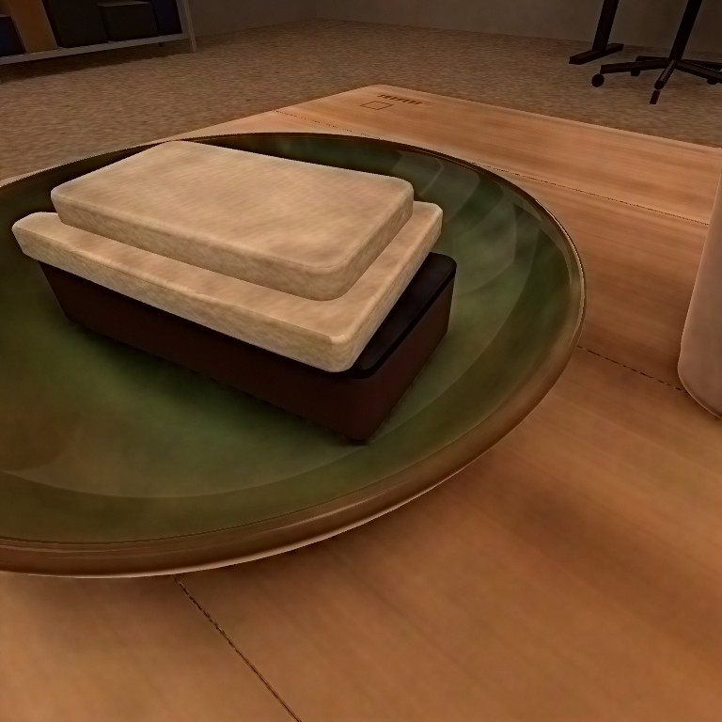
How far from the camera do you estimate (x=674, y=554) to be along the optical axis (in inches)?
5.17

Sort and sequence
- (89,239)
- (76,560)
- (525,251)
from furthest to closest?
(525,251) > (89,239) > (76,560)

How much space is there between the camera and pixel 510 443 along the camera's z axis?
0.526 ft

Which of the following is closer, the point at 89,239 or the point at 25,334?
the point at 89,239

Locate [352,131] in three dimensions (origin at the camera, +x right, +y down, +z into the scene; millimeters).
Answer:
(-8, -195, 420)

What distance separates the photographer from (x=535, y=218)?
0.161 meters

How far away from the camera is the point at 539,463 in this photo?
15.4 centimetres

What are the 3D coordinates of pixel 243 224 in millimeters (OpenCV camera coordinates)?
(-30, -35, 127)

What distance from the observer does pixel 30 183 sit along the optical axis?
0.186m

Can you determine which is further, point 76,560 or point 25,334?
point 25,334

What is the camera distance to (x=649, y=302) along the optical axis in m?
0.221

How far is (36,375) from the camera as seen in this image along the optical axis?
15.6 centimetres

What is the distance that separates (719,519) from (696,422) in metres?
0.038

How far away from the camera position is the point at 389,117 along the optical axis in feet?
1.480

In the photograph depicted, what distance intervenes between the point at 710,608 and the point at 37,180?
0.833 ft

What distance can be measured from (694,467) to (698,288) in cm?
5.8

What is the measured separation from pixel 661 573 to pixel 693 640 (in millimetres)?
16

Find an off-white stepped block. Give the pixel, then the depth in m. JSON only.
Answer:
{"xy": [285, 229], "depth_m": 0.124}
